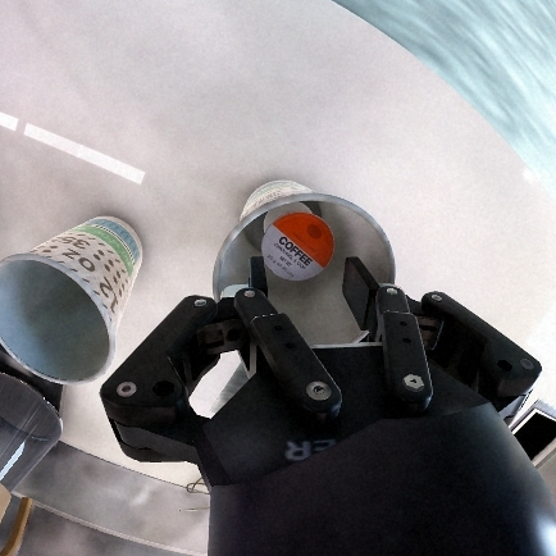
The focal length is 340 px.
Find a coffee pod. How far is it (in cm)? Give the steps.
Pixel: (291, 241)
Edges: (261, 240), (334, 240)
Size in the image = 334 - 261 = 73 px
True size ≈ 4.5 cm
Distance from the camera = focal length · true size / size in the image = 340 · 4.5 / 73 = 21.0 cm
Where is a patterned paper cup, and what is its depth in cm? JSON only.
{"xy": [40, 301], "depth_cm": 21.1}
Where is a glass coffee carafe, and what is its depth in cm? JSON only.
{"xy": [3, 441], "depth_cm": 24.7}
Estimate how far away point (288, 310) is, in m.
0.206
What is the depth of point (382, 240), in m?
0.142
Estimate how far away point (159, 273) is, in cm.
27.5
